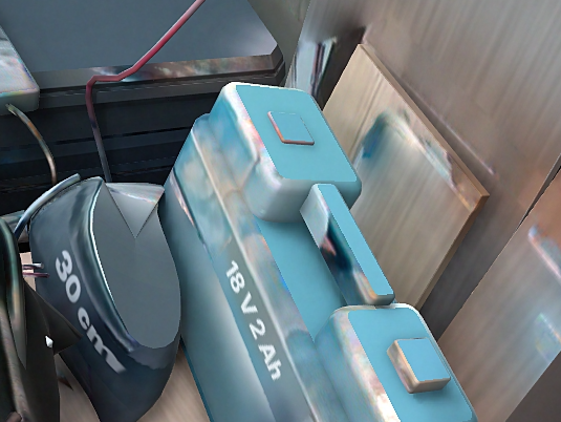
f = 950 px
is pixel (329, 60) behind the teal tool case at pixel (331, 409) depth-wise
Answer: Yes
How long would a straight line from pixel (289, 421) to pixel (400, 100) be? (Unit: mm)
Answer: 406
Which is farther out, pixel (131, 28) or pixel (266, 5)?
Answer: pixel (266, 5)
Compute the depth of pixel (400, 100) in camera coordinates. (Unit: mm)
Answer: 1077
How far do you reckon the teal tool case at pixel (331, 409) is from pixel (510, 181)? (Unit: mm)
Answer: 339
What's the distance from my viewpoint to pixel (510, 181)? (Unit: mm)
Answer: 995
